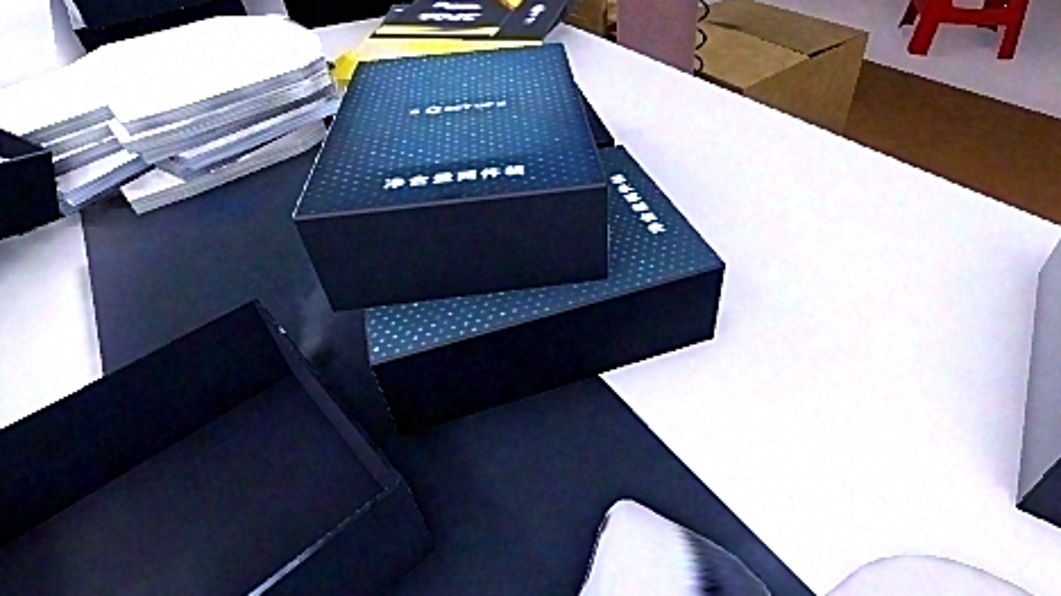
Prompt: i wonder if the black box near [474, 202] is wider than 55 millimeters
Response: Yes

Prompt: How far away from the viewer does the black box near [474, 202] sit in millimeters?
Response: 237

